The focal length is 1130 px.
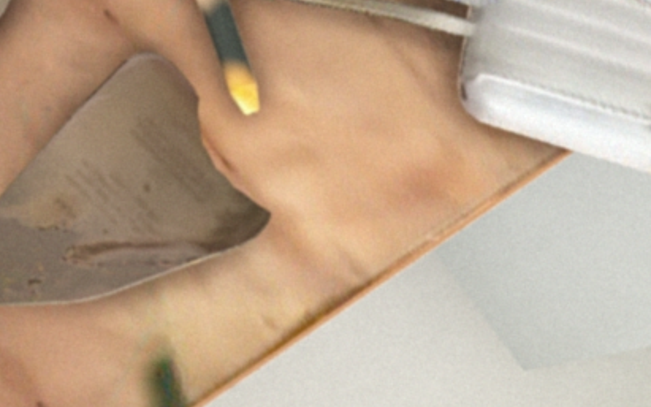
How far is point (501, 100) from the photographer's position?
0.37 m

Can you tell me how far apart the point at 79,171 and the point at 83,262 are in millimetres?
28

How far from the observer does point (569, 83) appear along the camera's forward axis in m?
0.38

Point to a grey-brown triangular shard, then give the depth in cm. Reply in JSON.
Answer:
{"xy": [157, 209], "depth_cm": 36.3}

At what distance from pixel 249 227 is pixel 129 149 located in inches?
1.74

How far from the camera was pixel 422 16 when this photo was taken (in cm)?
38.0

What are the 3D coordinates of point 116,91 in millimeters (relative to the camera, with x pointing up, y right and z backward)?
(36, -64, -368)

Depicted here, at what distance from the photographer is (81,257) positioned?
1.169 ft

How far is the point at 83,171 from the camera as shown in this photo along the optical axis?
36.2 cm

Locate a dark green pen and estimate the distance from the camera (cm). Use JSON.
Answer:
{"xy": [217, 18], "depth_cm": 37.4}

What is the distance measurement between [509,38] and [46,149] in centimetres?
15.1

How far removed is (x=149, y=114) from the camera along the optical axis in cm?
37.0

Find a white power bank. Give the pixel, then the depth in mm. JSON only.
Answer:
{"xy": [528, 7], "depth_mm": 381}

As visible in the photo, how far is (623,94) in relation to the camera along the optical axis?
1.243 ft

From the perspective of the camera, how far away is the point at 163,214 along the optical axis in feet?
1.19

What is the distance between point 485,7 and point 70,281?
6.24 inches

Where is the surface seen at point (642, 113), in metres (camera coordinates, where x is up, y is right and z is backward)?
(0.031, 0.109, -0.378)
